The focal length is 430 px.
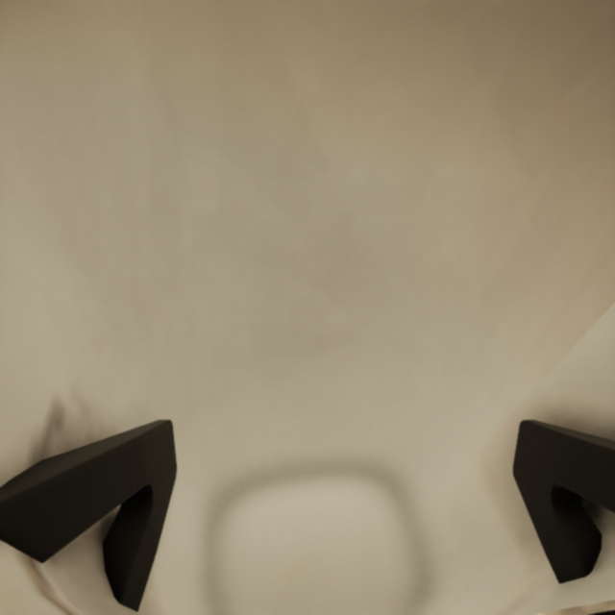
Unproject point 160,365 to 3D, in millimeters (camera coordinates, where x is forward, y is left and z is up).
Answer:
(106, 36, -14)

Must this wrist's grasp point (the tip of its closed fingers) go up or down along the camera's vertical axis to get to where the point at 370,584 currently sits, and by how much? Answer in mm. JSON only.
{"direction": "down", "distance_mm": 77}

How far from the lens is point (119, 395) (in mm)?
94

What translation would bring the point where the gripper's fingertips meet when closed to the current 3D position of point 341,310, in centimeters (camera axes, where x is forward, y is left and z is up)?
(1.5, 0.0, 3.0)

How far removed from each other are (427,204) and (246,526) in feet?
0.502

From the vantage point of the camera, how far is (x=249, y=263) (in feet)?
0.308

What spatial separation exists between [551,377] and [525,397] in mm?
12

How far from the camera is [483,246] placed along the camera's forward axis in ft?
0.307

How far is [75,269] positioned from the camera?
71 millimetres

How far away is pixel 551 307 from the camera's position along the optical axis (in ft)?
0.297

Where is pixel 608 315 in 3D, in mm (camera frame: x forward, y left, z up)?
(77, -54, -1)

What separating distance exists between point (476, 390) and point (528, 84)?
8.2 cm

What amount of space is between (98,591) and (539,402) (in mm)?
93

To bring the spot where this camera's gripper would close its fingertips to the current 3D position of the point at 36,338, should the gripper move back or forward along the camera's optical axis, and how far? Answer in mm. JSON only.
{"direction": "back", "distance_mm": 34}

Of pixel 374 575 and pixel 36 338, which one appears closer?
pixel 36 338

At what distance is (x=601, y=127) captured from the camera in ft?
0.225

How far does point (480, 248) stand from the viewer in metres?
0.094

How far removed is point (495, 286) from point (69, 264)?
0.286 feet

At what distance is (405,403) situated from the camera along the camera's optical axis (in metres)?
0.151

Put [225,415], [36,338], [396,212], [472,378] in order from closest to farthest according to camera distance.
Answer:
[36,338], [396,212], [472,378], [225,415]

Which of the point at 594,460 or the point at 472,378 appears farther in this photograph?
the point at 472,378

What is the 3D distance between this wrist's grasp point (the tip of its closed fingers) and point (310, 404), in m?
0.054

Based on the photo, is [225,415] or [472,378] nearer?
[472,378]

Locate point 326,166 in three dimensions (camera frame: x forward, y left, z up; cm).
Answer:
(7.8, -0.3, 2.5)

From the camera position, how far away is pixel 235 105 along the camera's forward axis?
0.220 feet

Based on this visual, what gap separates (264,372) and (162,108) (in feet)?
0.268

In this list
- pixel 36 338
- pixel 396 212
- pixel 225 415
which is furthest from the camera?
pixel 225 415
